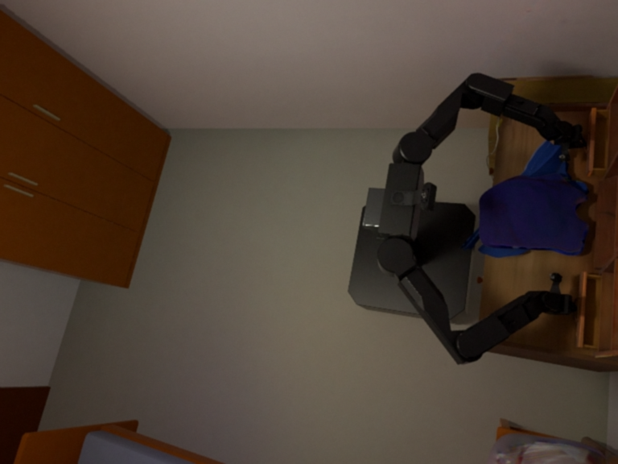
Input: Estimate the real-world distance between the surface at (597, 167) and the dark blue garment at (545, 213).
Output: Estimated: 0.29 meters.
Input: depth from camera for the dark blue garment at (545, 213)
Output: It's about 1.65 meters away.
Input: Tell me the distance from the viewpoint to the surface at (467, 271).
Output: Its depth is about 2.26 meters.
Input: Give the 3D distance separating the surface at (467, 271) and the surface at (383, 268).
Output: Just about 0.91 meters.
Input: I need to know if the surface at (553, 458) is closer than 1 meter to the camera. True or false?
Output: False.
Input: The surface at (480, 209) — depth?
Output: 1.73 meters, roughly.
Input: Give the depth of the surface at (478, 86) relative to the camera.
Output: 1.67 meters, roughly.
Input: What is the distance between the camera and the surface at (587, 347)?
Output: Looks like 1.55 meters.
